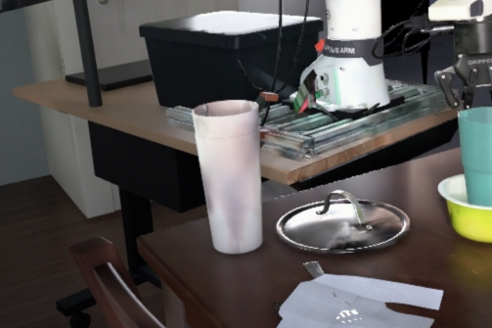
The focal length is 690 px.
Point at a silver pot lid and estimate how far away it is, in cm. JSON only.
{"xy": [349, 230], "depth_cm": 95.7}
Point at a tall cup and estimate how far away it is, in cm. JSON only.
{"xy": [231, 138], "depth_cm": 88.3}
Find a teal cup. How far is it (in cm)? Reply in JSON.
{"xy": [488, 166], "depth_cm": 88.3}
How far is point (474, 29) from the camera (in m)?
1.002
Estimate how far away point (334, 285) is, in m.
0.820
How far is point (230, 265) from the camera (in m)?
0.904
